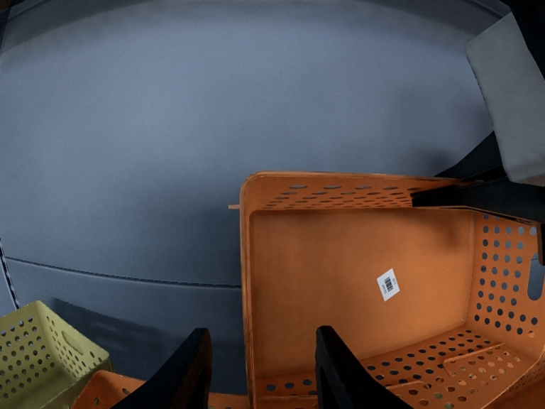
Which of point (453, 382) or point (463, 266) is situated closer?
point (453, 382)

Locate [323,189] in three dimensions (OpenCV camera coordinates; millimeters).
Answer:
(22, -6, 116)

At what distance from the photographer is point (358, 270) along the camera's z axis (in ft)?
0.71

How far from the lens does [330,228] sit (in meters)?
0.21

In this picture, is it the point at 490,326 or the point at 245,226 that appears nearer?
the point at 245,226

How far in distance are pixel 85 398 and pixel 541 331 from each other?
1.349 ft

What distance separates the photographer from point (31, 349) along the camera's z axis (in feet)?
0.68

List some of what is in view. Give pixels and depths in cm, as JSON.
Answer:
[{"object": "orange basket", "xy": [414, 292], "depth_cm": 22.7}, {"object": "pale yellow basket", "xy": [46, 391], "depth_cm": 19.7}]

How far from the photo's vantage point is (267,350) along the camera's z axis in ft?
0.65

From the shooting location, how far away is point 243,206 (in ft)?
0.28

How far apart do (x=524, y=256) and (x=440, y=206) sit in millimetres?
184

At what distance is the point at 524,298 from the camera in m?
0.17

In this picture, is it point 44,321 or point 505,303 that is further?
point 44,321

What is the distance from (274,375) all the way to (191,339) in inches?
6.12

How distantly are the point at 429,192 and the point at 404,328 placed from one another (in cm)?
17.2

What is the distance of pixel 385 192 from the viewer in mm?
127

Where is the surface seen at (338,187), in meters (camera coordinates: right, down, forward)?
(0.029, -0.007, 0.113)

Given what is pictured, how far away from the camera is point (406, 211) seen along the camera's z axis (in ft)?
0.74
